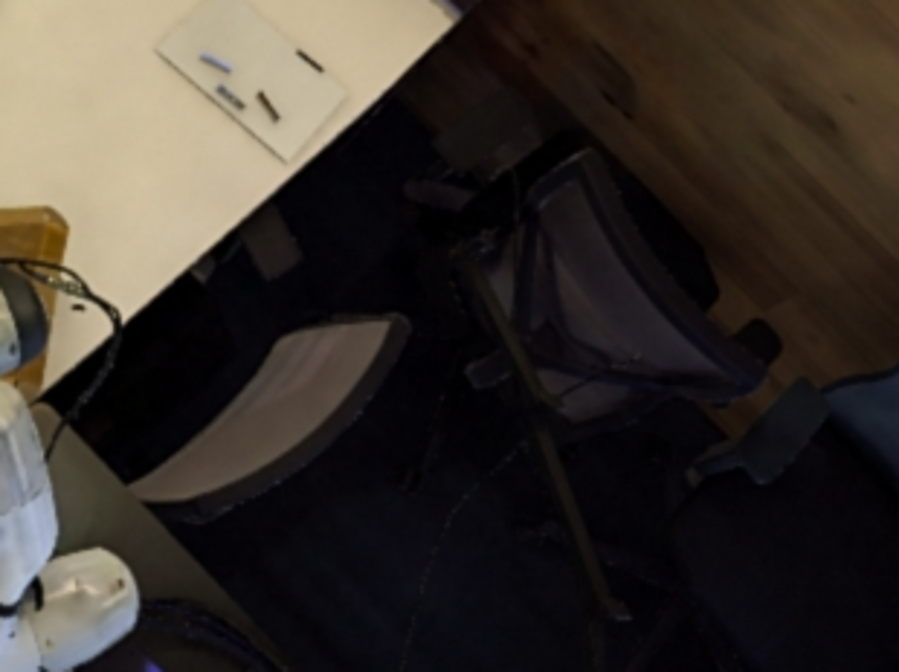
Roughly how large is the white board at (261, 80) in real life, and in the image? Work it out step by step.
Physical span: about 29.4 cm
Endpoints: (188, 17), (315, 127)
Span in pixels = sqrt((315 - 188)^2 + (127 - 17)^2) = 168 px
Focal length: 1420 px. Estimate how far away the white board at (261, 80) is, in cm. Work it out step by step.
Depth = focal length * physical span / span in pixels = 1420 * 29.4 / 168 = 248.5 cm
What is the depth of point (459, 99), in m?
3.328
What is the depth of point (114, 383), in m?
2.437
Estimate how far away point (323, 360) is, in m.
2.190
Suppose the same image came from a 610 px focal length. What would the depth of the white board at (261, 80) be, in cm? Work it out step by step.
Depth = focal length * physical span / span in pixels = 610 * 29.4 / 168 = 106.8 cm
